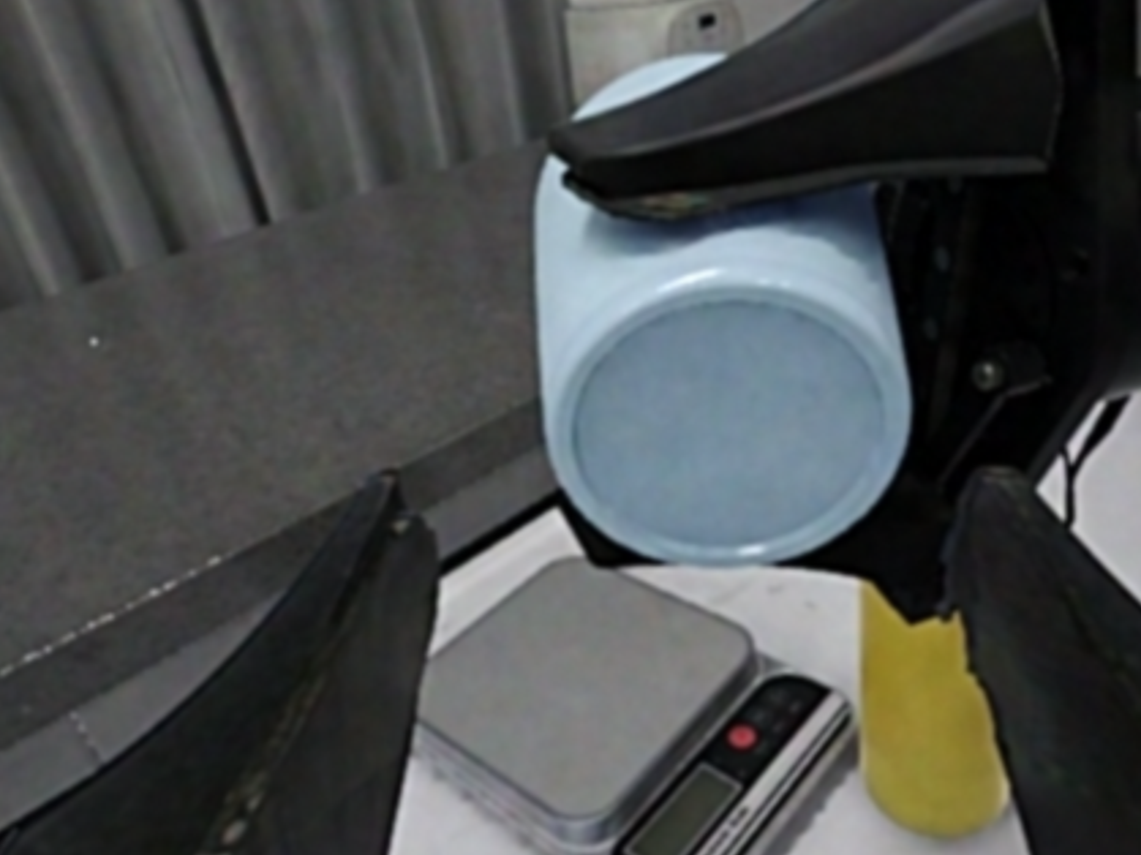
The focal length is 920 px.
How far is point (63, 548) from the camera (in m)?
0.513
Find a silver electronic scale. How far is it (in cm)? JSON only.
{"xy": [529, 690], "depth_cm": 45.2}
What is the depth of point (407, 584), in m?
0.128
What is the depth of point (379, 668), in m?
0.116
